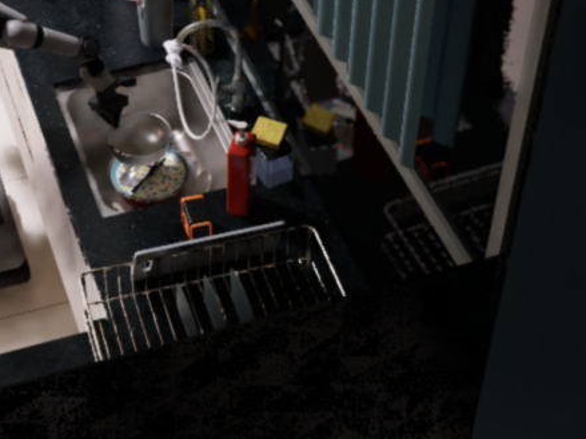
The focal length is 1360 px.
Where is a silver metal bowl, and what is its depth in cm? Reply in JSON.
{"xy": [142, 135], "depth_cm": 385.3}
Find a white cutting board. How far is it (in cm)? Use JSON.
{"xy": [176, 248], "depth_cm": 317.5}
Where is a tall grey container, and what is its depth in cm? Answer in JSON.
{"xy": [158, 0], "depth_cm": 385.3}
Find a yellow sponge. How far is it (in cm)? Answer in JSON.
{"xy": [276, 130], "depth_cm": 350.0}
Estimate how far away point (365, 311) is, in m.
2.43
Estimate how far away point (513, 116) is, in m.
2.26
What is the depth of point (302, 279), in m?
3.32
